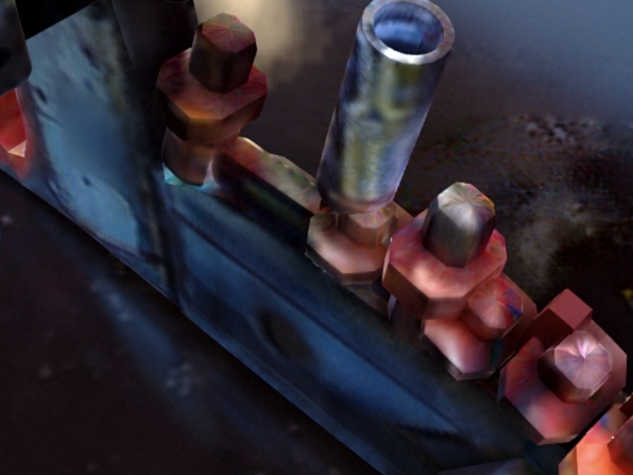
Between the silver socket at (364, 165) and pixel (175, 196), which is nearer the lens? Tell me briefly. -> The silver socket at (364, 165) is nearer the lens.
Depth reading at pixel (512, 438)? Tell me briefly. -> Estimated at 15.6 cm.
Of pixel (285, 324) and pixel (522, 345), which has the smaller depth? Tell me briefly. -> Pixel (522, 345) is closest.
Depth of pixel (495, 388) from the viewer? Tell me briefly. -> Approximately 15.5 cm.
